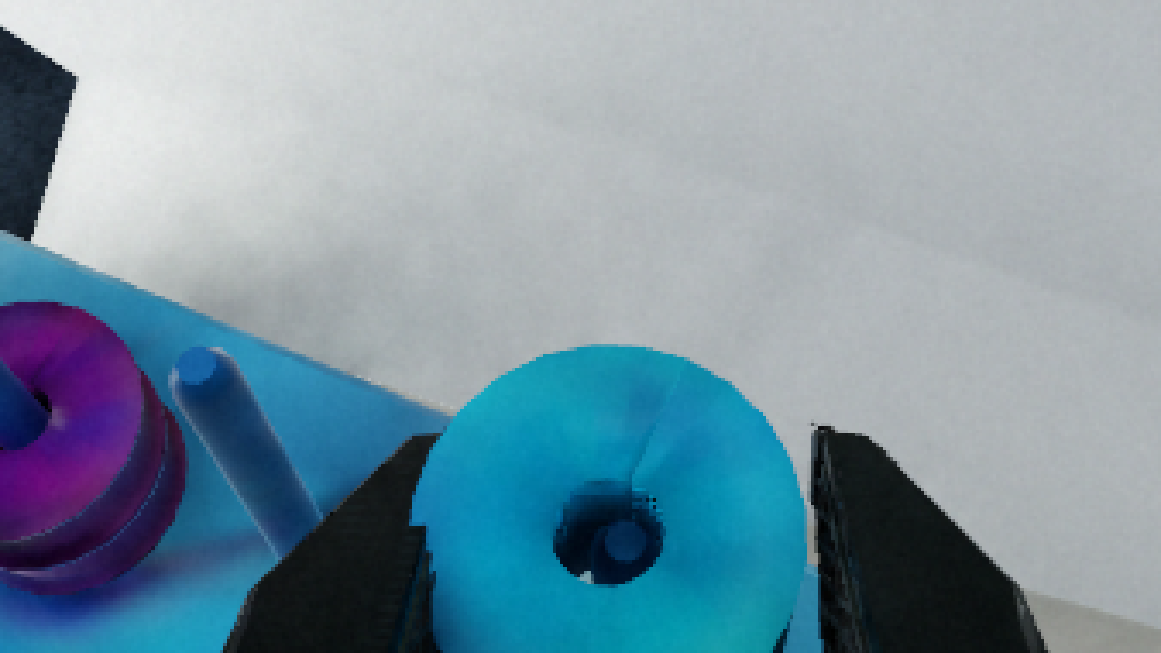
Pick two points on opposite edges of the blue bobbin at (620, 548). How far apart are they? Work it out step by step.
Real size ≈ 1.9 cm
Opposite edges: (426, 548), (806, 548)
Size in pixels = 806 - 426 = 380 px
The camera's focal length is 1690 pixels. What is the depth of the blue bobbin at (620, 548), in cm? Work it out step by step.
Depth = focal length · real size / size in pixels = 1690 · 1.9 / 380 = 8.4 cm
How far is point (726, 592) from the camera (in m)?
0.085
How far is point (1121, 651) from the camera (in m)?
0.154
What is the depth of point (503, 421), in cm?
9.0
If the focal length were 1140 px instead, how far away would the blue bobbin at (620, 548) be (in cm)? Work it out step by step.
Depth = focal length · real size / size in pixels = 1140 · 1.9 / 380 = 5.7 cm
